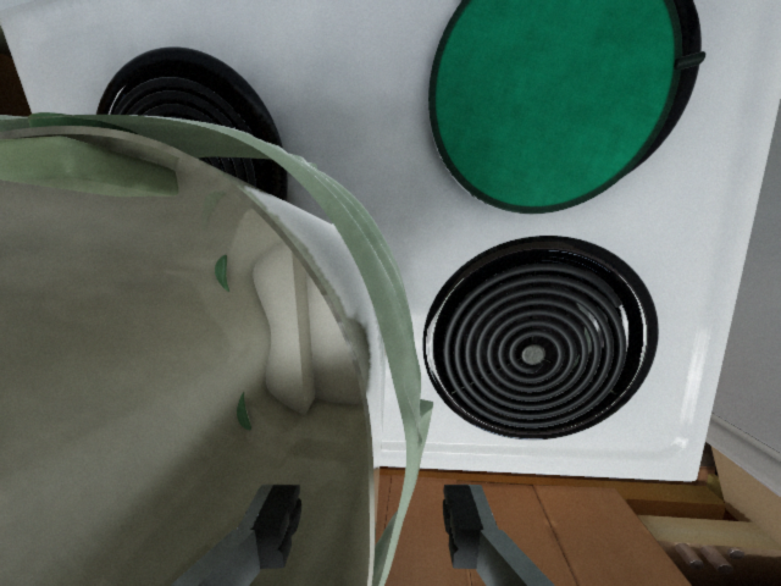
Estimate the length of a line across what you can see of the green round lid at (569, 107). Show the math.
Physical size ≈ 19.1 cm
Edge pixels: (428, 107), (670, 107)
Apparent size = 670 − 428 = 242 px
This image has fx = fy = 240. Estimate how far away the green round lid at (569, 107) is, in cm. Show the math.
Depth = focal length × physical size / apparent size = 240 × 19.1 / 242 = 18.9 cm
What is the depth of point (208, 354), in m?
0.202
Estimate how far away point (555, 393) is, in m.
0.268
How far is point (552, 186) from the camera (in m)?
0.210
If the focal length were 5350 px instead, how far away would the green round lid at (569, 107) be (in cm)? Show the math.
Depth = focal length × physical size / apparent size = 5350 × 19.1 / 242 = 422.3 cm
